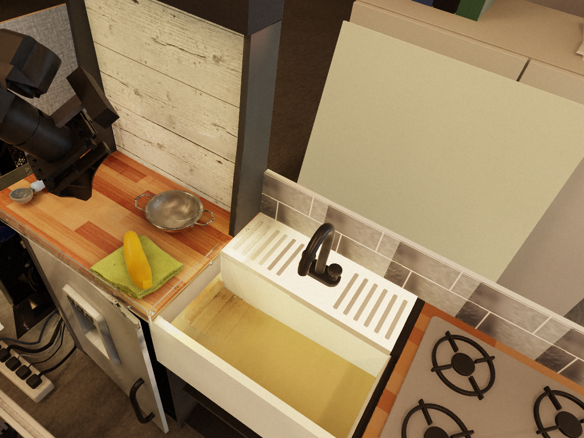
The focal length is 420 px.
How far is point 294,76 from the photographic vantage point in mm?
2268

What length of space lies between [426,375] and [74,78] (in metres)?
0.63

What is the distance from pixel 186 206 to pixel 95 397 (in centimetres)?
59.4

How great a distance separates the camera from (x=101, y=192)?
775 millimetres

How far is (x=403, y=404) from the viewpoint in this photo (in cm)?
56.5

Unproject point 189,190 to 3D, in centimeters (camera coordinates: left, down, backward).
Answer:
(19.6, -5.4, -80.6)

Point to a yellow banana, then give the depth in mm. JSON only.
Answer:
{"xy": [135, 265], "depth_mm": 629}

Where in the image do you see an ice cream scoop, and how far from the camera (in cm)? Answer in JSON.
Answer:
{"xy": [16, 197], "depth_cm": 73.3}

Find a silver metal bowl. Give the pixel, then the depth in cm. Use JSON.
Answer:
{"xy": [167, 203], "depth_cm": 76.3}

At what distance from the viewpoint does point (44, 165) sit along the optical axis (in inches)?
22.80

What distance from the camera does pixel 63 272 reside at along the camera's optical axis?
72.6 centimetres

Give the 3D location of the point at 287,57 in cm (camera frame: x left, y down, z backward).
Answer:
(2.8, -91.9, -240.7)

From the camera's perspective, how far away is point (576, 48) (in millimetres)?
1037

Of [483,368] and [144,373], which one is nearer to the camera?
[483,368]

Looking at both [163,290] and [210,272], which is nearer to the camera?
[163,290]

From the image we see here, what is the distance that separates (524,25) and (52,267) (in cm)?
125.1

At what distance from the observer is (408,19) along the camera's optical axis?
104.4 centimetres

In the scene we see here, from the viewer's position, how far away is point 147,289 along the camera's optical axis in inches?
25.00

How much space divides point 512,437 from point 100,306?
63.2cm

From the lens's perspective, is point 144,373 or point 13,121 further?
point 144,373
